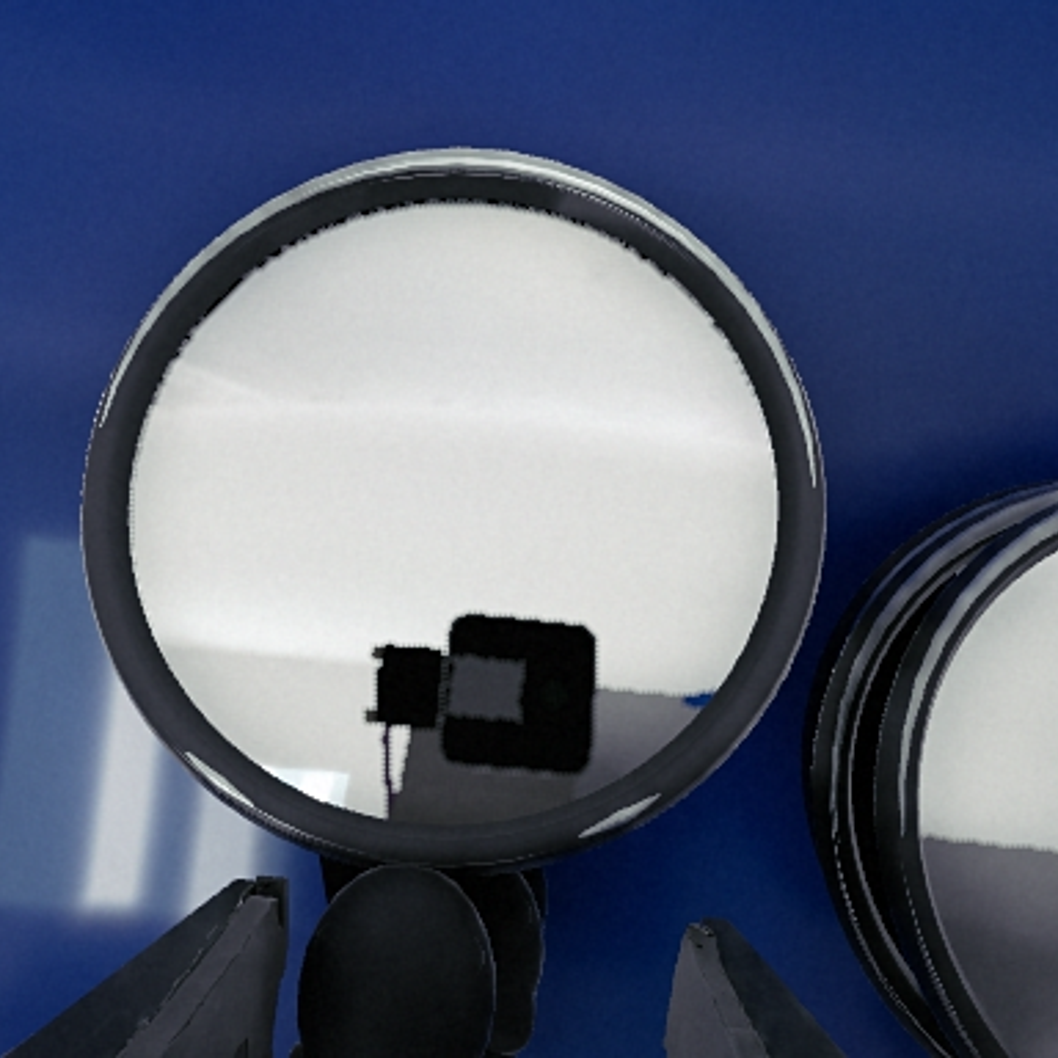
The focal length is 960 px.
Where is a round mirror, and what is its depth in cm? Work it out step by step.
Pixel: (378, 560)
Endpoints: (192, 776), (715, 253)
Apparent size = √((715 - 192)² + (776 - 253)²) = 740 px
Actual size ≈ 7.9 cm
Depth = focal length × actual size / apparent size = 960 × 7.9 / 740 = 10.2 cm
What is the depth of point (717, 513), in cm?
10.4
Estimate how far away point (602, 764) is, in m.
0.098
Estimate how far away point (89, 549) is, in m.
0.102
